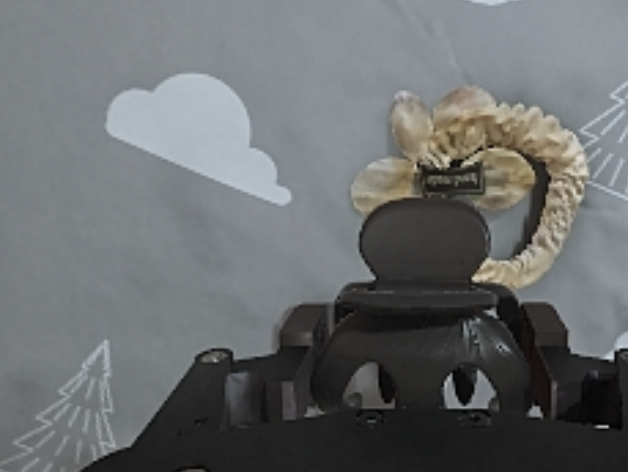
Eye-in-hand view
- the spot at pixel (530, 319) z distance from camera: 0.118 m
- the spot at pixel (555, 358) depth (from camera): 0.106 m
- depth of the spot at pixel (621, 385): 0.088 m
